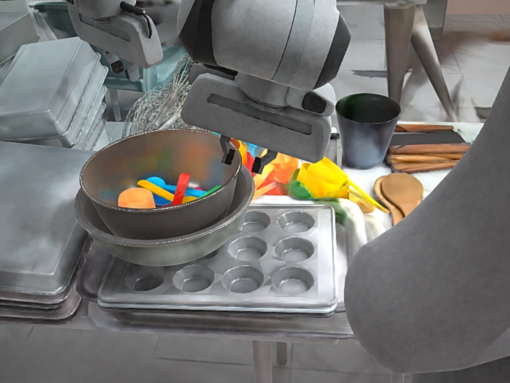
Query: Find the distance between the dark tapered container located at [362, 118] and the camera.
[A] 21.8 inches [B] 47.6 inches
Result: [B] 47.6 inches
Query: need width of the dark tapered container located at [362, 118]
[A] 4.2 inches [B] 7.3 inches
Result: [A] 4.2 inches
Query: Which is further into the scene, the loaf pan located at [22, 90] or the steel bowl located at [176, 255]?
[A] the steel bowl [B] the loaf pan
Result: [B] the loaf pan
Query: Please report the distance between the lens and the wooden handled utensil located at [414, 167].
[A] 45.3 inches [B] 24.6 inches
Result: [A] 45.3 inches
Query: Please determine how far apart the dark tapered container located at [362, 118] and the loaf pan located at [22, 90] are.
[A] 103.2 inches [B] 51.7 inches [C] 25.9 inches
Result: [C] 25.9 inches
